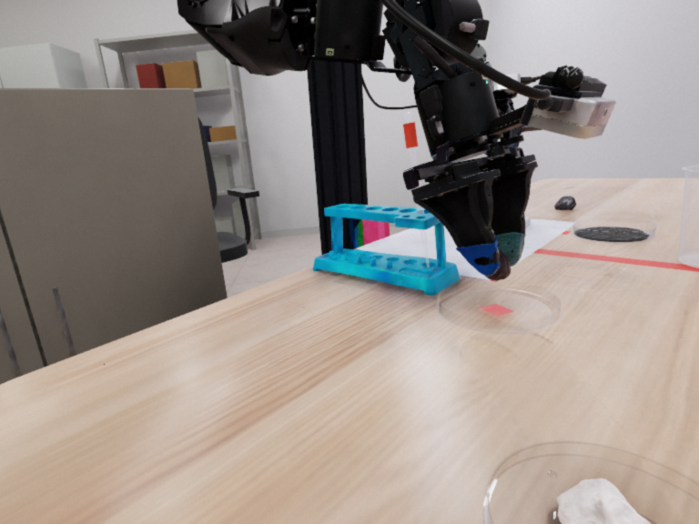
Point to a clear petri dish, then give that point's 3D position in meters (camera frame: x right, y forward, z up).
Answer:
(502, 306), at (0.131, 0.383, -0.038)

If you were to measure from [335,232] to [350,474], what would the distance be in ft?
1.140

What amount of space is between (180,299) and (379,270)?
763 mm

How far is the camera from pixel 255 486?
0.203 meters

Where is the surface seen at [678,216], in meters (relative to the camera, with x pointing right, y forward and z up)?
(0.464, 0.649, 0.064)

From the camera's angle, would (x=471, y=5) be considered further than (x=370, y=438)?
Yes

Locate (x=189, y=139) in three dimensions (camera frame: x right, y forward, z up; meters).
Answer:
(-0.391, 1.020, 0.298)

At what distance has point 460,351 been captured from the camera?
1.037ft

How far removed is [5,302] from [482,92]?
0.915 m

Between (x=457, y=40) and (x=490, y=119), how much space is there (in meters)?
0.066

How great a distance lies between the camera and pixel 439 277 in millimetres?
428

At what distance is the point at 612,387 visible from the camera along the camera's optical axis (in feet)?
0.870

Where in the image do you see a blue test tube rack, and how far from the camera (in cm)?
[355, 265], 47.9 cm

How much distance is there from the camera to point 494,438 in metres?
0.228

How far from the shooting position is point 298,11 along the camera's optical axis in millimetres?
376

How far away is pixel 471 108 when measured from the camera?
1.073 ft

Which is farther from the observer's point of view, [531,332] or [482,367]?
[531,332]

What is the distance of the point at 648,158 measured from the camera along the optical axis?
6.166 ft

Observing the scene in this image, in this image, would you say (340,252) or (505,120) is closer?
(505,120)
